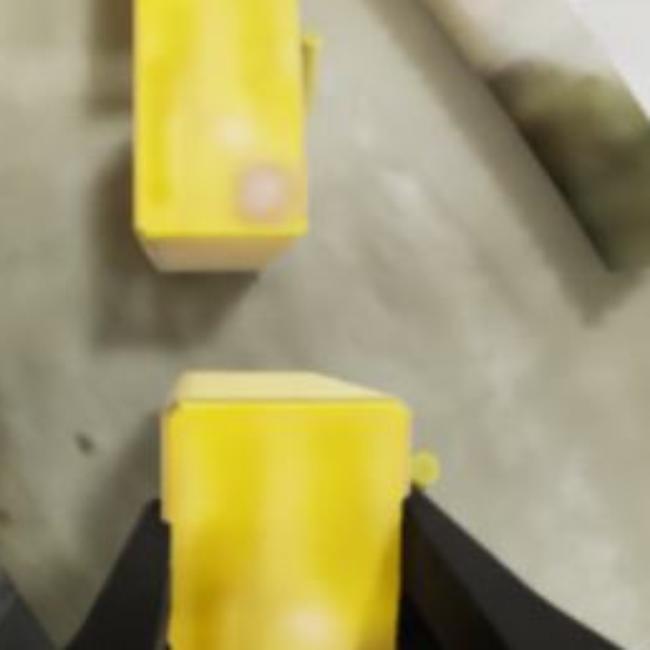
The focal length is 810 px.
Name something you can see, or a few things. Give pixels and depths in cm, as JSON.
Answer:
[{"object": "yellow carton", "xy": [235, 449], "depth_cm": 9.7}]

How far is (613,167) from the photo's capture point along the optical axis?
205 mm

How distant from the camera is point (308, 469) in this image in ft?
0.32

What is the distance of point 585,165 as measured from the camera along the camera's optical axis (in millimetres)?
217

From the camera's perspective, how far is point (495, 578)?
0.263 feet

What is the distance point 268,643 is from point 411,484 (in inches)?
1.08

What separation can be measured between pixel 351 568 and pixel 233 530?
0.02m

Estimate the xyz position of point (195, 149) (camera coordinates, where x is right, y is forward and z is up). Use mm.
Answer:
(-23, 140, 31)

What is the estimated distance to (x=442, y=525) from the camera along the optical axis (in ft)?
0.30

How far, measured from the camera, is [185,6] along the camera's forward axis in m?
0.14

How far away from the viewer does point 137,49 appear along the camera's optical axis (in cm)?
13.9

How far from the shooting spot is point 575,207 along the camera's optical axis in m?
0.24

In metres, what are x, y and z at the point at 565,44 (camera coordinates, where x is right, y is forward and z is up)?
(0.062, 0.188, 0.068)
